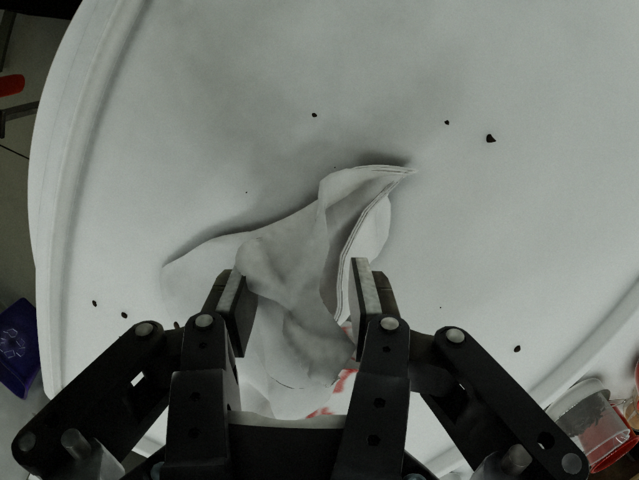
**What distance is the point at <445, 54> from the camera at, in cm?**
Approximately 13.7 centimetres.

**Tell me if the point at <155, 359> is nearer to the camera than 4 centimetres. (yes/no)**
no

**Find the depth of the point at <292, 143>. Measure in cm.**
Approximately 16.0 centimetres.

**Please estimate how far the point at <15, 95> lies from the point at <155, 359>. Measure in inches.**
Straight line: 54.1 inches.

